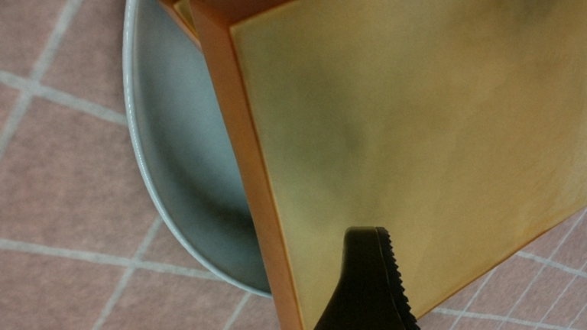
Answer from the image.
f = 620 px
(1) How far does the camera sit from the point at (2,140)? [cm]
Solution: 13.3
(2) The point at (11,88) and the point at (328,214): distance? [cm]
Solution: 7.1
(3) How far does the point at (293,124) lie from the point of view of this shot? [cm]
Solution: 11.1
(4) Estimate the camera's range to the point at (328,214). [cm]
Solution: 13.0
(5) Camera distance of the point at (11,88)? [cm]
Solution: 12.8
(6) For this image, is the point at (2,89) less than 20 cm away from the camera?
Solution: yes
